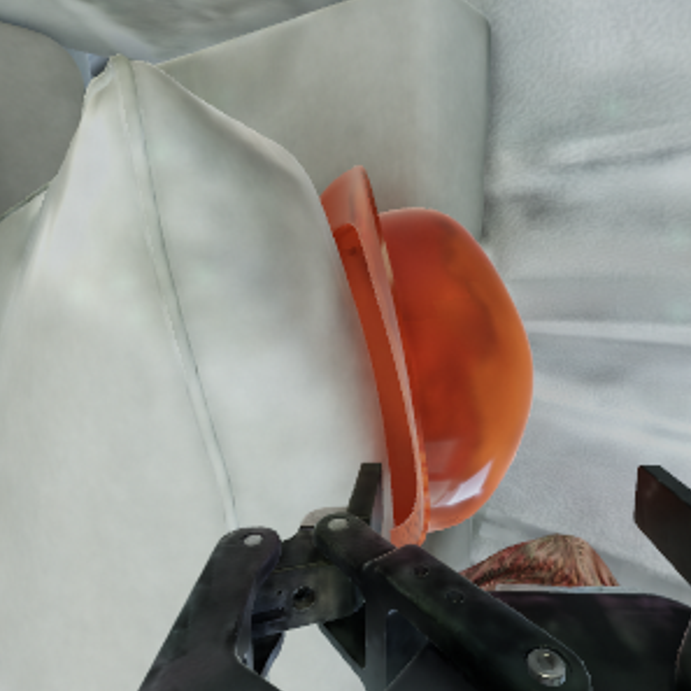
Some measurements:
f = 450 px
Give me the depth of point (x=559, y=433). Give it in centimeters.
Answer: ~38 centimetres
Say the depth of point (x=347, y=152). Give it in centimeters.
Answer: ~36 centimetres
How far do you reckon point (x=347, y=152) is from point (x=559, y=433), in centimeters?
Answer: ~30 centimetres
